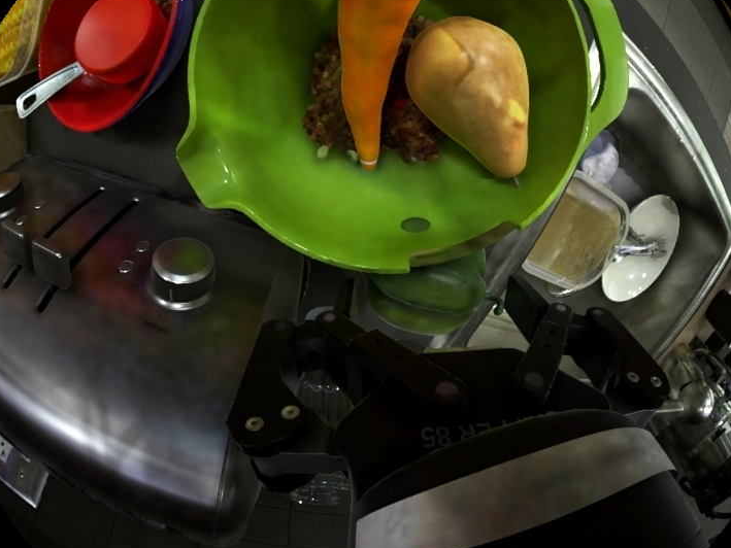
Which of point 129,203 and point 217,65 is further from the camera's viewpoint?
point 129,203

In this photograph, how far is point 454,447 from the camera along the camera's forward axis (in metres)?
0.043

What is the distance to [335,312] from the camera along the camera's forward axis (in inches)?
4.67

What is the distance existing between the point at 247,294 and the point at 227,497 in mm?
98

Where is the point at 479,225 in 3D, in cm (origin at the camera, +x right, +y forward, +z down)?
(6.4, 16.2, -2.7)

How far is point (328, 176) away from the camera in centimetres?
18.5

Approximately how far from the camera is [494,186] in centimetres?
16.8

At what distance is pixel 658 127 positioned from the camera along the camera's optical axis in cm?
19.2

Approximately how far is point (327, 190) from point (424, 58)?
0.097m

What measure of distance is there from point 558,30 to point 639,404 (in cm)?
17.0

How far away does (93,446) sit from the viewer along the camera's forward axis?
0.241 feet

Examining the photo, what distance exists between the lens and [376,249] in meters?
0.166

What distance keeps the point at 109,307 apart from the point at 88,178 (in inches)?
5.12

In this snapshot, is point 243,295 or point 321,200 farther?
point 321,200

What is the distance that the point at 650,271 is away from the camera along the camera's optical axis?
42.0 cm

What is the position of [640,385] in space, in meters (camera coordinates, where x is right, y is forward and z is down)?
(0.087, 0.064, 0.037)

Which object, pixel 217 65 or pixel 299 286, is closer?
pixel 217 65
